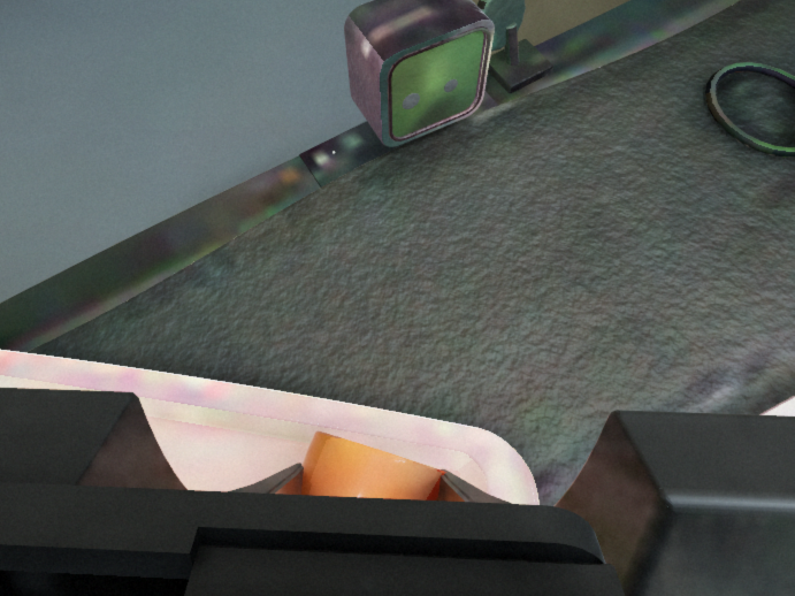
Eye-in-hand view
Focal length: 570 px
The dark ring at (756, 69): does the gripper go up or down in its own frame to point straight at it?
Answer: Move up.
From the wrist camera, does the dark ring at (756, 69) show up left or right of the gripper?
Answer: Hmm, right.
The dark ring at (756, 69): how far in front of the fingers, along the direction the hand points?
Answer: The dark ring at (756, 69) is 6.6 in ahead.
